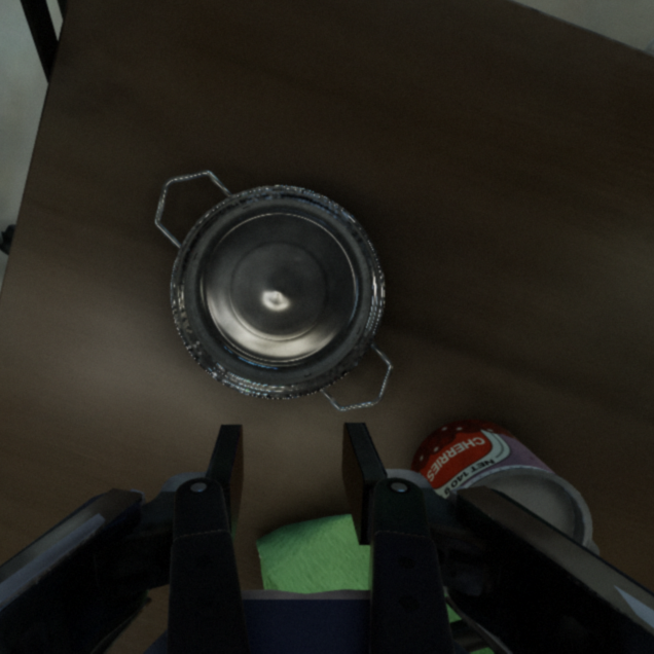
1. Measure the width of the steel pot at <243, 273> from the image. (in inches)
Approximately 4.0in.
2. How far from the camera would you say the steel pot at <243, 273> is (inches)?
Roughly 9.0in.
